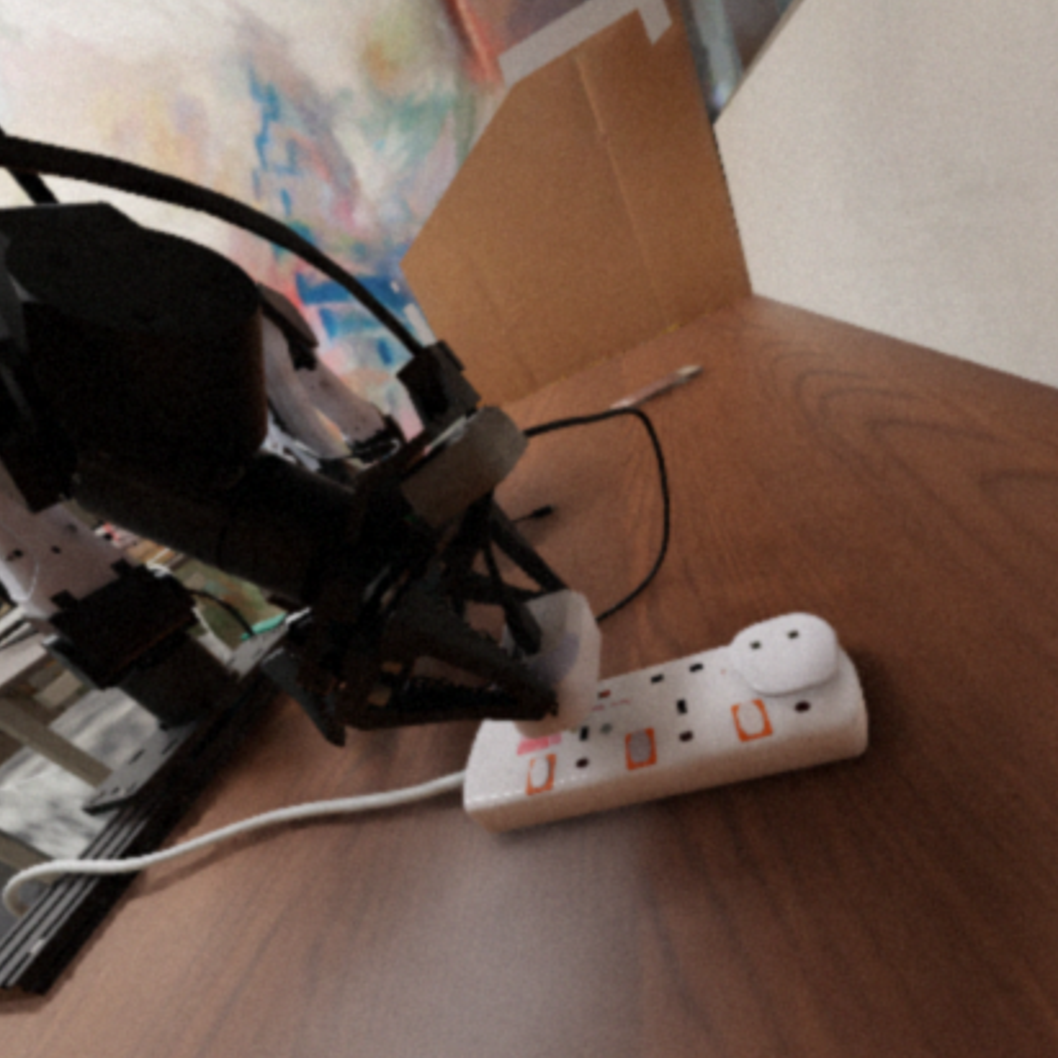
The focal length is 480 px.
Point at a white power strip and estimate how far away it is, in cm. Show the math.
Position in the image: (686, 701)
Edge pixels: (465, 770), (859, 686)
Size in the image = √((859 - 465)² + (770 - 686)²) = 403 px
Physical size ≈ 20.4 cm
Distance from the camera = focal length · physical size / size in the image = 480 · 20.4 / 403 = 24.3 cm
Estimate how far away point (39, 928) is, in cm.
31.4
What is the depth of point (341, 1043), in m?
0.20
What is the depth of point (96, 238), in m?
0.14
